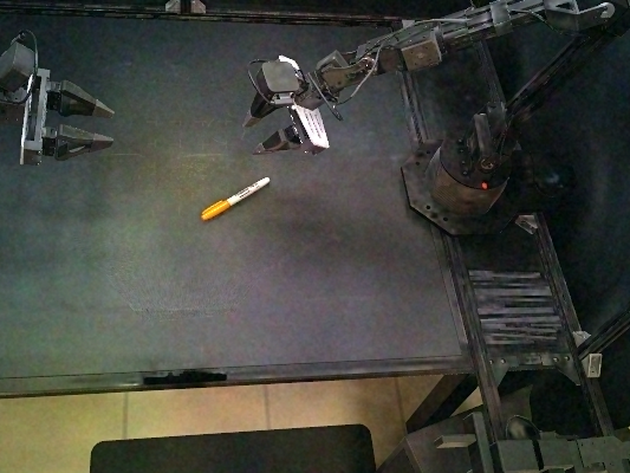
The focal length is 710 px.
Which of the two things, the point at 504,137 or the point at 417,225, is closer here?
the point at 504,137

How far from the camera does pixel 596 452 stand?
73.5 cm

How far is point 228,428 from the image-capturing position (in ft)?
5.700

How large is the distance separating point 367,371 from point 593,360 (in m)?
0.347

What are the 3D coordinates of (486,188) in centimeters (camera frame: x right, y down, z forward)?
(27.7, -7.7, 113.9)

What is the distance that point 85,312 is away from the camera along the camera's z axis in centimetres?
103.6

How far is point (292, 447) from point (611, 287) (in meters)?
0.930

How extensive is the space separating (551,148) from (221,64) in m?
0.644

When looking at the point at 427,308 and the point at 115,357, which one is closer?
the point at 115,357

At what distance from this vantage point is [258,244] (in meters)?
1.140

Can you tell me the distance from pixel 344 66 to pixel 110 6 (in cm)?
60.2

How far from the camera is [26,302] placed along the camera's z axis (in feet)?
3.386

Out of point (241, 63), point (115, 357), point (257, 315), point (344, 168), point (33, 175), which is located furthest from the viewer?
point (241, 63)

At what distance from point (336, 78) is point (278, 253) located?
0.305 meters

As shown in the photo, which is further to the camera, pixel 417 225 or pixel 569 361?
pixel 417 225

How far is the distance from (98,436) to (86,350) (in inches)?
30.34

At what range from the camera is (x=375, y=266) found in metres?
1.149

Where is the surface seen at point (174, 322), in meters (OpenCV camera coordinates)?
(-0.208, 0.127, 1.048)

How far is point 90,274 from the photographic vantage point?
3.509 feet

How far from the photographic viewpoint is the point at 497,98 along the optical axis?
137.0cm

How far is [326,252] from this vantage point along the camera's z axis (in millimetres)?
1150

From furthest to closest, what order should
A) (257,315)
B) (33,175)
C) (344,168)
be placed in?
(344,168)
(33,175)
(257,315)

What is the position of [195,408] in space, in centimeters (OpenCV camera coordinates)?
(-29.6, 42.6, 175.2)
